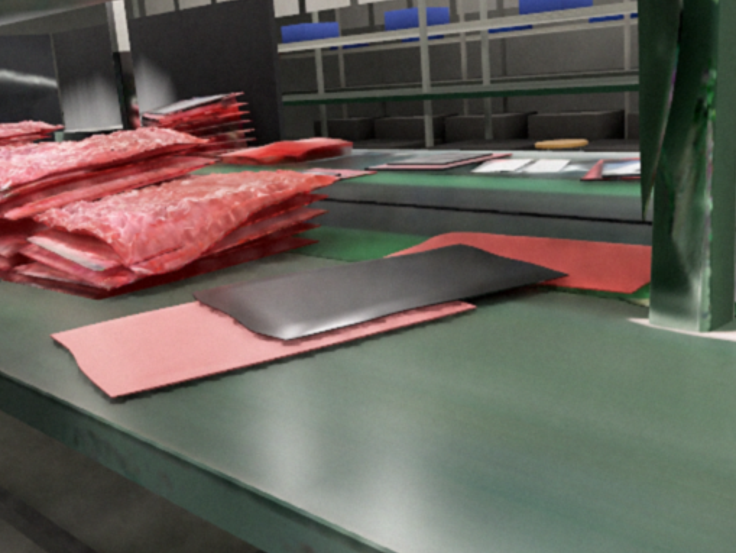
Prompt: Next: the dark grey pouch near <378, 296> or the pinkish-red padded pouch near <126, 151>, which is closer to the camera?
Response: the dark grey pouch

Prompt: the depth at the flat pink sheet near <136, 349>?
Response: roughly 0.663 metres

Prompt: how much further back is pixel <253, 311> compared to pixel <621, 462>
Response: roughly 0.283 metres

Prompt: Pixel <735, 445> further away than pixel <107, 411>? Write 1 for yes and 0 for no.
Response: 0

